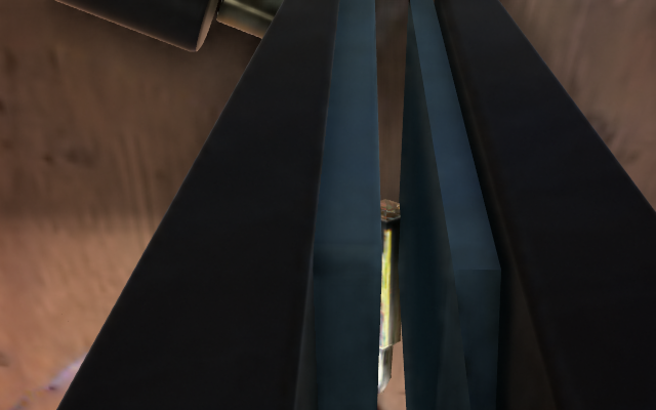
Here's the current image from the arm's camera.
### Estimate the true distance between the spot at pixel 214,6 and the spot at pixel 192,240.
~44mm

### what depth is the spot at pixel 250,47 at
~74mm

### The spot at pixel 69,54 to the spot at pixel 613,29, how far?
~59mm

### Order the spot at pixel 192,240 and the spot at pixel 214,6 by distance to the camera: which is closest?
The spot at pixel 192,240

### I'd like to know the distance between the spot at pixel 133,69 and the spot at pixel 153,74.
~2mm

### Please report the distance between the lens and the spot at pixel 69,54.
~75mm

